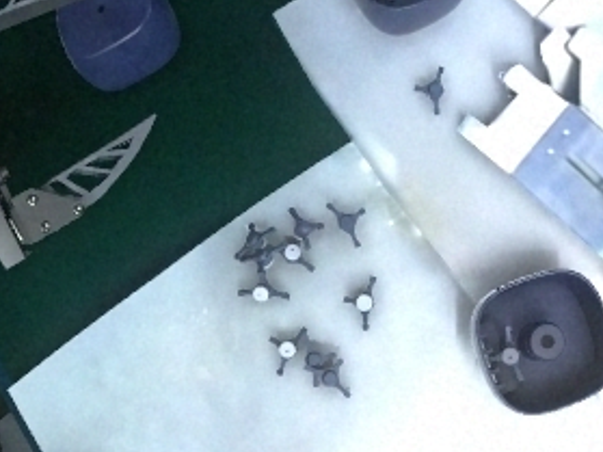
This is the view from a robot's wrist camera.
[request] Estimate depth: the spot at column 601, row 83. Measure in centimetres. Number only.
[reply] 43.1
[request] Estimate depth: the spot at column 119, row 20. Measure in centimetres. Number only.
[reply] 46.2
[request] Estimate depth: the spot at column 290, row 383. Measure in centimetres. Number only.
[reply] 45.0
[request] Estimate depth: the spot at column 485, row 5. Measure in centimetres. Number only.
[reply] 47.7
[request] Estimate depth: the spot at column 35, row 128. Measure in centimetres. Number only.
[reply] 52.1
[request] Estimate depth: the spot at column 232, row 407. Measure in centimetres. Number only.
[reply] 45.4
